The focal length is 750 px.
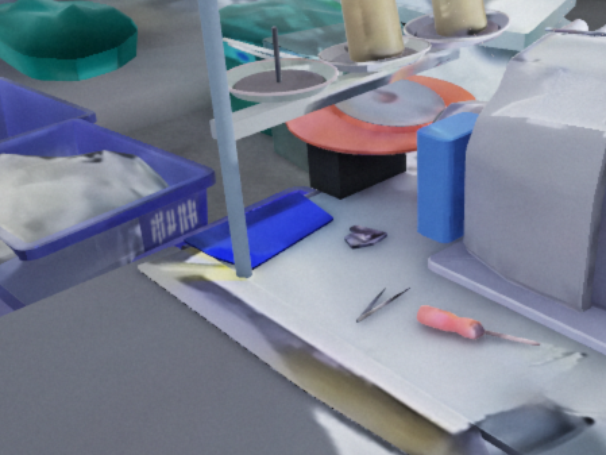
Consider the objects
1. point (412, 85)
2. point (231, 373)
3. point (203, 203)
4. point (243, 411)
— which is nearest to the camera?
point (243, 411)

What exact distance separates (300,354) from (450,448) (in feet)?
0.57

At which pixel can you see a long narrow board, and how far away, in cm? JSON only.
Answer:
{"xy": [324, 367], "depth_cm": 67.1}

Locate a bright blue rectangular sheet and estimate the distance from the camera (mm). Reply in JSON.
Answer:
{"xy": [266, 239], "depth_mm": 893}

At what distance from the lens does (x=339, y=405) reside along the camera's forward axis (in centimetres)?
62.4

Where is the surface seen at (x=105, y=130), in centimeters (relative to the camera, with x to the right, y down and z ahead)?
(-59.2, -29.2, 228.0)

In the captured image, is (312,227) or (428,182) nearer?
(428,182)

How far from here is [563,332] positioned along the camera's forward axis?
26.95 inches

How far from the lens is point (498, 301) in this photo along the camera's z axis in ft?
2.42

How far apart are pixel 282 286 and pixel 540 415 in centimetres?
30.8

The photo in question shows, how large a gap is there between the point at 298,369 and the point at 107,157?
1524mm

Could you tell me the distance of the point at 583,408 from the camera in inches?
23.59

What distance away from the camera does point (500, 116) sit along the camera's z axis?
28.47 inches

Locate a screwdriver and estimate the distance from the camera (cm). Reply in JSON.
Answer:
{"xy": [439, 316], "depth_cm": 70.1}

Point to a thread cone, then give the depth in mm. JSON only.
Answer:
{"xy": [363, 15], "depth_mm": 840}

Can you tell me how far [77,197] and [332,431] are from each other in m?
1.35

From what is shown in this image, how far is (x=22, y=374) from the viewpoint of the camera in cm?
70.3

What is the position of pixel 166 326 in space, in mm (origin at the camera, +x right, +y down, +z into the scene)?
(-136, 99, 756)

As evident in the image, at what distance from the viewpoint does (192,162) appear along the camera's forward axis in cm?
199.2

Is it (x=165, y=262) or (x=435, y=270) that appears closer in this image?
(x=435, y=270)

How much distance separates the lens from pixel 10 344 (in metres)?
0.75
